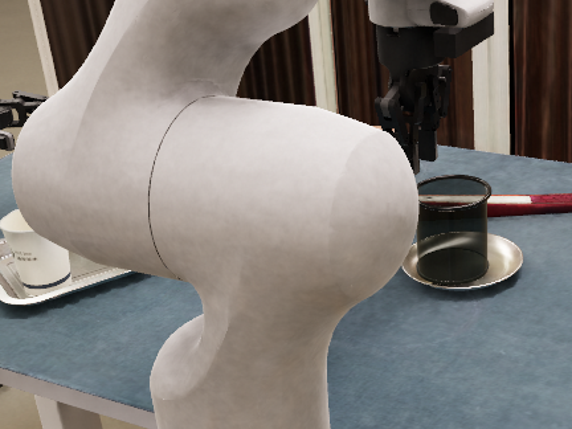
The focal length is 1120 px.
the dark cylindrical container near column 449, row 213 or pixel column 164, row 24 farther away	the dark cylindrical container near column 449, row 213
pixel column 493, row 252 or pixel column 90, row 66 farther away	pixel column 493, row 252
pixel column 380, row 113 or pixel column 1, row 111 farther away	pixel column 1, row 111
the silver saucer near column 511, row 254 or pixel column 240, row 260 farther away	the silver saucer near column 511, row 254
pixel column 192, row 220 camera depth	0.60 m
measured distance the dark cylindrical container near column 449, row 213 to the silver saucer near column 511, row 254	0.12 m
